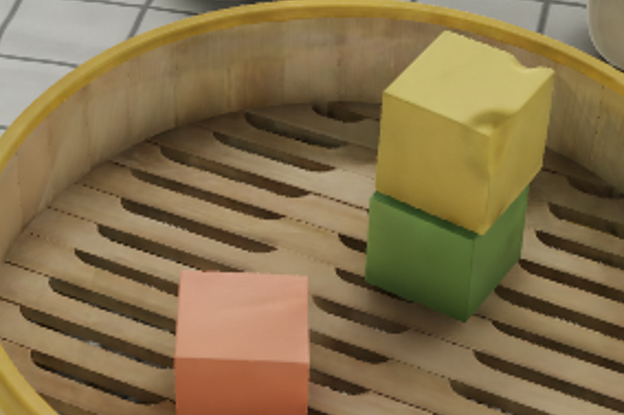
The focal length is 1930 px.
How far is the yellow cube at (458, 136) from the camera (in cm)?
52.6
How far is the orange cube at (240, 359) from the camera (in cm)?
50.0
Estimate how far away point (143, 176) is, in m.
0.61
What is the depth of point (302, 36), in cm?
61.1
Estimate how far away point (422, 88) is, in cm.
52.3
